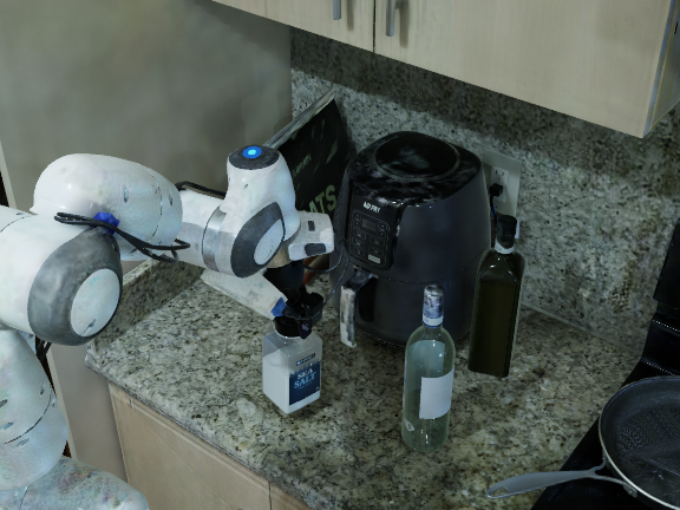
In this image, the depth of the clear bottle at column 426, row 354 is roughly 4.9 ft.
In this image, the depth of the dark green bottle at column 495, row 299 is roughly 5.4 ft.
In this image, the depth of the sea salt container at column 294, row 376 is roughly 5.2 ft.
In this image, the depth of the black pan at column 665, row 449 is roughly 5.0 ft.
In this image, the depth of the spot at pixel column 403, row 41 is roughly 4.6 ft.
In this image, the depth of the spot at pixel column 580, row 203 is roughly 5.6 ft.
Ranking the spot at pixel column 177, row 47 and the spot at pixel column 216, row 231 by depth, the farther comes out as the spot at pixel column 177, row 47.
The spot at pixel column 145, row 64 is at a depth of 5.4 ft.
